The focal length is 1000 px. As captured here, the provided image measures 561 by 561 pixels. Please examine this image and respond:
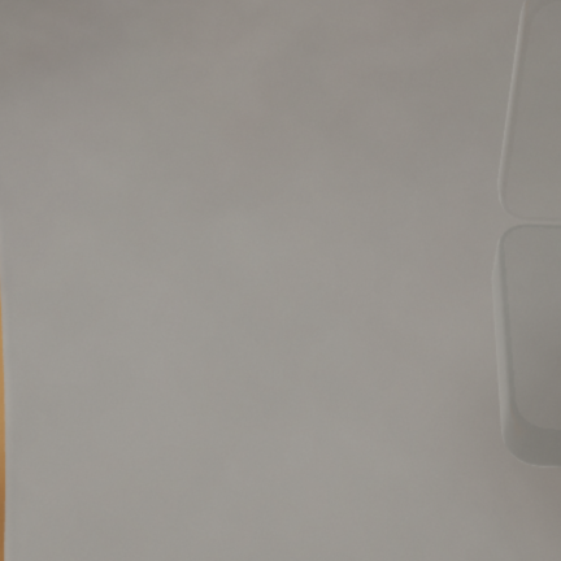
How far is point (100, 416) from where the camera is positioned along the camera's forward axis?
0.667ft

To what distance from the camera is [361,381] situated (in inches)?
8.10

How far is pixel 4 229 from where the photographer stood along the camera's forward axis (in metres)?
0.239

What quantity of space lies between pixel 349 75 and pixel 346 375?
0.098 meters

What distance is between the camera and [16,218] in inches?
9.48

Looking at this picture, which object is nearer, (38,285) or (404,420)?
(404,420)

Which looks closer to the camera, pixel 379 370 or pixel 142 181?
pixel 379 370

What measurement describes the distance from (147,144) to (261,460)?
3.82 inches

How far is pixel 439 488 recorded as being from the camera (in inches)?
7.44

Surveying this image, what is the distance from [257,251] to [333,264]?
1.8cm

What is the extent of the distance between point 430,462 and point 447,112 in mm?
104

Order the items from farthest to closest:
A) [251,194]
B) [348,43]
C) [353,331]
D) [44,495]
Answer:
[348,43]
[251,194]
[353,331]
[44,495]

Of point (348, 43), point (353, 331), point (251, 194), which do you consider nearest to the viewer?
point (353, 331)

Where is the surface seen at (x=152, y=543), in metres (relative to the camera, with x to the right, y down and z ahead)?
(-0.023, 0.048, 0.185)

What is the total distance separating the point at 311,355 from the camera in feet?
0.691

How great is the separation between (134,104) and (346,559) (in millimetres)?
139

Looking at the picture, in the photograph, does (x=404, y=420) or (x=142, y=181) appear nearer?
(x=404, y=420)

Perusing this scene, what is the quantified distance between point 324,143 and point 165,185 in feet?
0.135

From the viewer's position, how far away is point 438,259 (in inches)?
8.91

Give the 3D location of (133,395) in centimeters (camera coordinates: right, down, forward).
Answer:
(-3.0, 2.3, 20.6)

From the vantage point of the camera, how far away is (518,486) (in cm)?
18.8

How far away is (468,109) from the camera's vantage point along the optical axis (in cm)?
25.9

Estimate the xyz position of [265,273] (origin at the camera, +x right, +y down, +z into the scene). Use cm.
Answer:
(-0.3, -0.2, 22.6)
